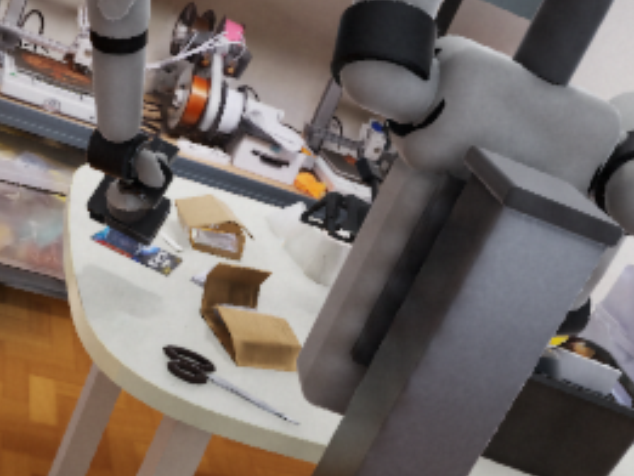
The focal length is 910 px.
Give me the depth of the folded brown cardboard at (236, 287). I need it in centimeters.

Looks like 140 centimetres.

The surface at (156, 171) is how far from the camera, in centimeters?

It's about 109 centimetres away.

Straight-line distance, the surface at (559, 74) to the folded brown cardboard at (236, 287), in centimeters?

Looks like 65 centimetres.

